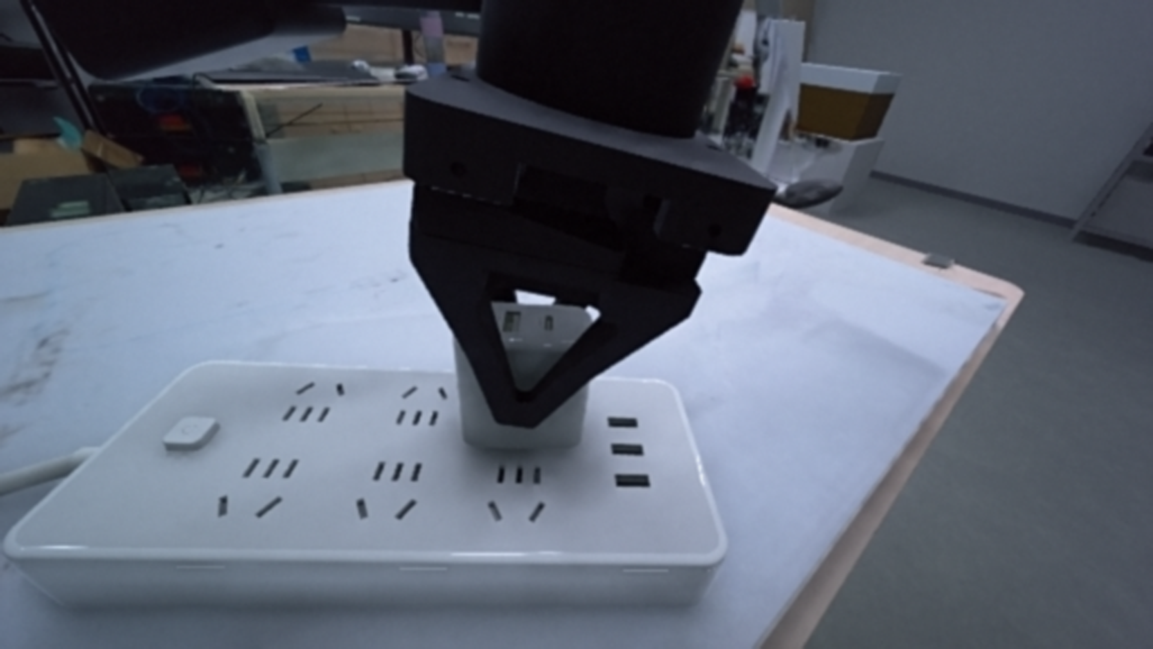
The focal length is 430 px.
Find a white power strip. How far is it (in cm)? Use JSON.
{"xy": [335, 480], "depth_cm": 14.6}
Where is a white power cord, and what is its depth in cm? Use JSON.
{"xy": [38, 471], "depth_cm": 15.5}
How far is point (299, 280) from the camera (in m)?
0.305
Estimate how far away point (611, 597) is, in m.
0.142
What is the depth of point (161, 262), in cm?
31.0
